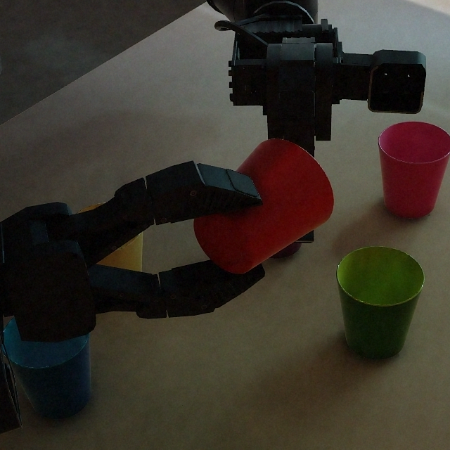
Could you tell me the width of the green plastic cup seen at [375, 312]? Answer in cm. Roughly 7 cm.
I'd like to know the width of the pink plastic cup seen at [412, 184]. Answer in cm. Roughly 7 cm.
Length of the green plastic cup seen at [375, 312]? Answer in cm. Roughly 10 cm.
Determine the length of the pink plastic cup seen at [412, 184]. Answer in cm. Roughly 10 cm.
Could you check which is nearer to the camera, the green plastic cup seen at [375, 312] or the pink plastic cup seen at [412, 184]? The green plastic cup.
